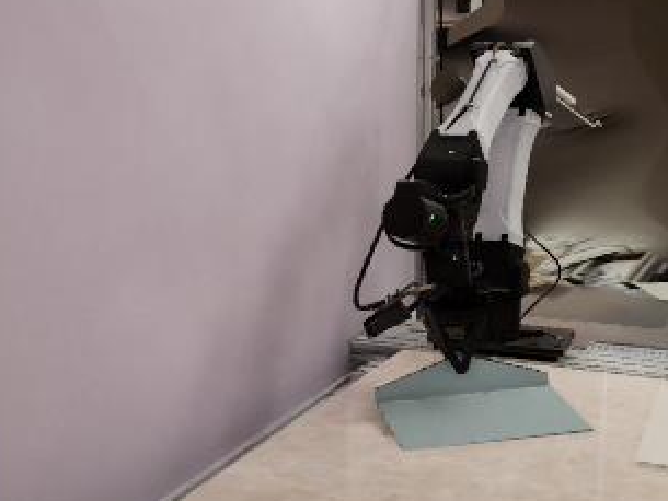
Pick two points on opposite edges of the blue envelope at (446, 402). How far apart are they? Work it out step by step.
True size ≈ 21.9 cm
Edge pixels: (379, 410), (556, 391)
Size in the image = √((556 − 379)² + (410 − 391)²) = 178 px
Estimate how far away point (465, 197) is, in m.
1.08
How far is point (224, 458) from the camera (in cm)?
106.1
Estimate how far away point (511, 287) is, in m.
1.27
